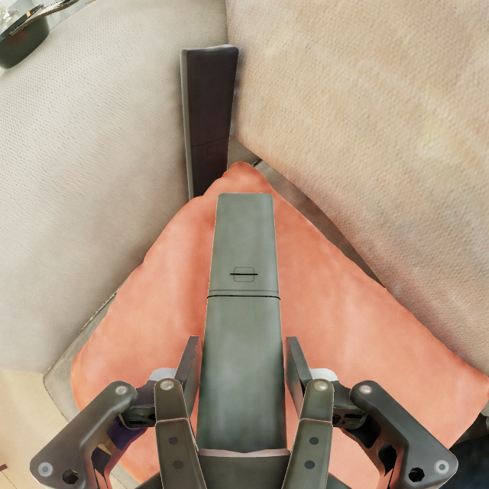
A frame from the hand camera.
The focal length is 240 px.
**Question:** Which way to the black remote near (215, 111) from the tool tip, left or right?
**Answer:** left

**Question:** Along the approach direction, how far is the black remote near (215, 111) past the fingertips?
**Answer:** roughly 4 inches

